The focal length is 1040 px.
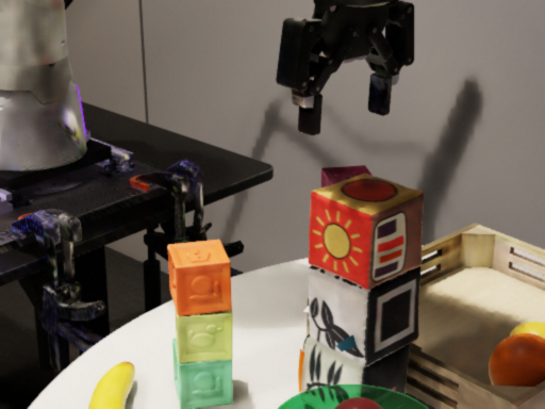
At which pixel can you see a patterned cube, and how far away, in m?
(356,333), 0.959 m

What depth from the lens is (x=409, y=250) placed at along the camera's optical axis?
95.5 cm

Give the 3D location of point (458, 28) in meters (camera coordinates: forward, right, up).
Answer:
(2.036, 0.363, 0.345)

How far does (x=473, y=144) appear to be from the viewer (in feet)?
6.869

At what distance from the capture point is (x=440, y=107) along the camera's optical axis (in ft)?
6.962

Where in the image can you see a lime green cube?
[208, 334]

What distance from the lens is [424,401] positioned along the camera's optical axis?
105.7cm

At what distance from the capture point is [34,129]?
1374 mm

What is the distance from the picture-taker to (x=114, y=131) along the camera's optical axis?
167.9 cm

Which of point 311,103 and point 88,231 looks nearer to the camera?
point 311,103

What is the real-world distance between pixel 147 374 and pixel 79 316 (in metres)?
0.160

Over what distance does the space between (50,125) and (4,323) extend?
4.729 feet

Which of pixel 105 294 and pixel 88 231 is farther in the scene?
pixel 105 294

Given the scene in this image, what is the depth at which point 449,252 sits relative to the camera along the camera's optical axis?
51.36 inches

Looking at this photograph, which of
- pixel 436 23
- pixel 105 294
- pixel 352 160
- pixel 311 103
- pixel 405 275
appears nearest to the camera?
pixel 311 103

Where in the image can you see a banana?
(124, 375)

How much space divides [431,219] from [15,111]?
110.6 cm

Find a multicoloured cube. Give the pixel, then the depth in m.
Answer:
(360, 211), 0.920 m

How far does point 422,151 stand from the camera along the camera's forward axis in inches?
86.15

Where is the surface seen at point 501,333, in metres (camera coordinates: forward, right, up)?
(1.178, 0.260, -0.146)

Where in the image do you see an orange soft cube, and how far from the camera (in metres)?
(204, 272), 0.998 metres

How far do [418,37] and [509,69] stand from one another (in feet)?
0.700
